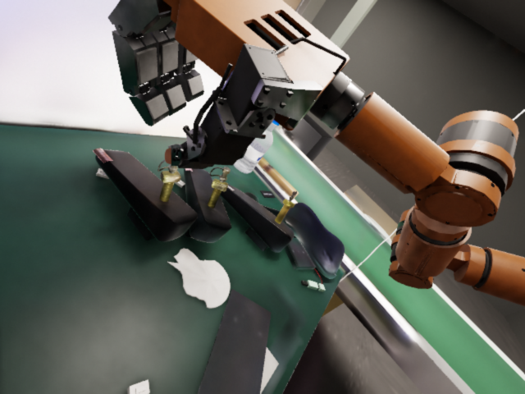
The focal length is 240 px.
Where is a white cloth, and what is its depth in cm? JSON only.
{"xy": [216, 283], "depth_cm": 38.3}
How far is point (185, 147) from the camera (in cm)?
22.2
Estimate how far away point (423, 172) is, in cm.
20.7
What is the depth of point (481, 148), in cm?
21.7
